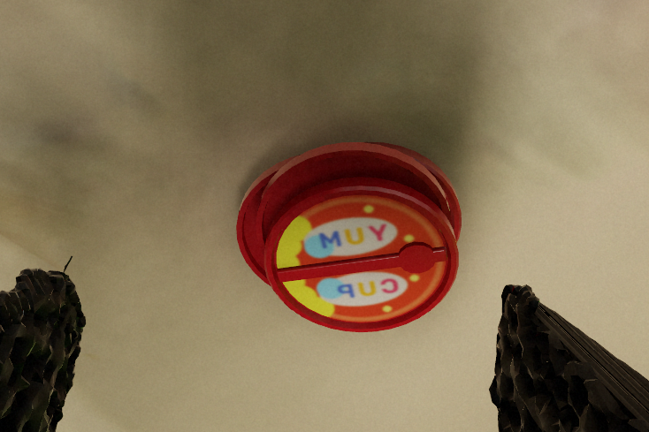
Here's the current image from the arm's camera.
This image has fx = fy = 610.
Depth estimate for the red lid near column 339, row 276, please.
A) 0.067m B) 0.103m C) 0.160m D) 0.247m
C)

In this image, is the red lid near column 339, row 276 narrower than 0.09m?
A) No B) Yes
B)

